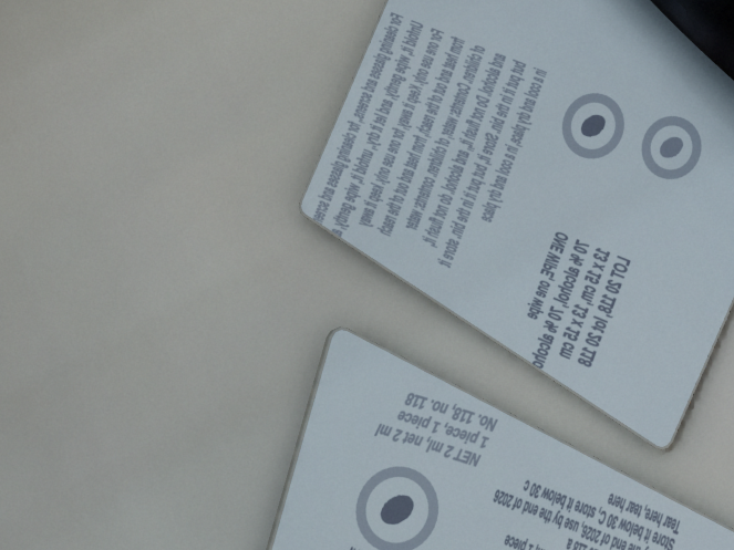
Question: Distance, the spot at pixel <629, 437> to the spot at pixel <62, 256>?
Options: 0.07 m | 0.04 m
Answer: 0.07 m

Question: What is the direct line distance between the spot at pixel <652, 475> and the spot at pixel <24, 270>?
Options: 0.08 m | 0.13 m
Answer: 0.08 m

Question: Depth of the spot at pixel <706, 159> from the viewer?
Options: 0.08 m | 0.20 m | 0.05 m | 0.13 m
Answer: 0.20 m

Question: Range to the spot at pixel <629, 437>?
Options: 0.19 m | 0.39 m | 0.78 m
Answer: 0.19 m

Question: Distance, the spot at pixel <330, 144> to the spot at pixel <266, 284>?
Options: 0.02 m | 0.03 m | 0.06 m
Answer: 0.02 m

